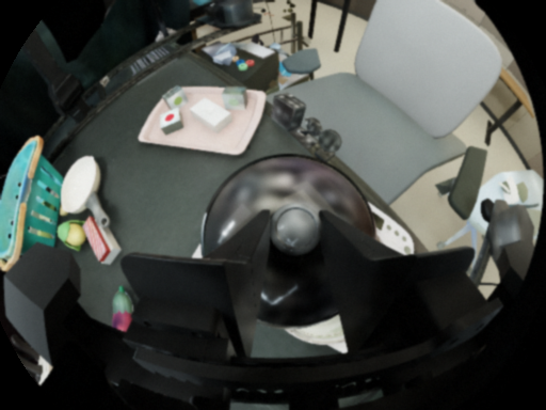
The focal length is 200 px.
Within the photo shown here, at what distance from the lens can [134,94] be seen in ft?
1.23

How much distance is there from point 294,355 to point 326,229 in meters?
0.22

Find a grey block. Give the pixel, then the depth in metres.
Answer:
(230, 95), 0.301 metres

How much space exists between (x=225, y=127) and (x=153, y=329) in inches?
12.90

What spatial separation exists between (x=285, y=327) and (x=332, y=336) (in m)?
0.07

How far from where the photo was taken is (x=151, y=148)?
31.5 cm

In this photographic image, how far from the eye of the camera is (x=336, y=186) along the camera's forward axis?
0.423 ft

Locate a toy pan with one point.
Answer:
(75, 187)

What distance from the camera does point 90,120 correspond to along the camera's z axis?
1.164ft

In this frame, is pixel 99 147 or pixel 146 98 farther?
pixel 146 98

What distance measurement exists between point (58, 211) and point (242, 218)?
47.8 centimetres

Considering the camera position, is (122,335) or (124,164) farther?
(124,164)

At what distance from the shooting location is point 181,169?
0.30 meters

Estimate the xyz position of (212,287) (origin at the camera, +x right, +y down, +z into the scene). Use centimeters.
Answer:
(-1.3, 1.8, 4.1)

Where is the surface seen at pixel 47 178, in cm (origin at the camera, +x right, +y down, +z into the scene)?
(-47.3, -5.5, 23.6)

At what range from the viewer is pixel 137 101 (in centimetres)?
36.3

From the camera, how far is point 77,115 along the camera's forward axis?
0.32 metres

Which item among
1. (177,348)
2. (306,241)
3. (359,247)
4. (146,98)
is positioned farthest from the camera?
(146,98)

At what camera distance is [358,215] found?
123mm
